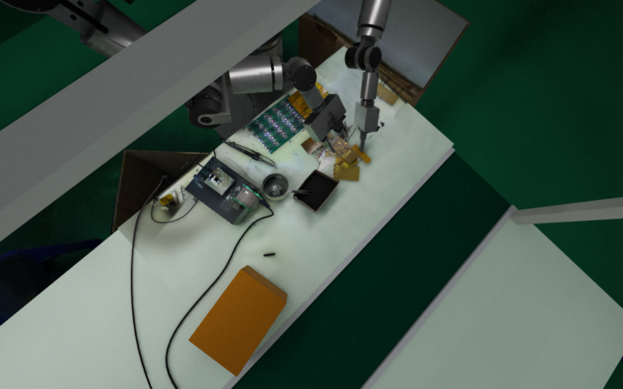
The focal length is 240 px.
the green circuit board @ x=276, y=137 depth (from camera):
0.897 m
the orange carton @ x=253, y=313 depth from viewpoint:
0.685 m
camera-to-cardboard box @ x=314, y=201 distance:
0.837 m
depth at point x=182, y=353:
0.750 m
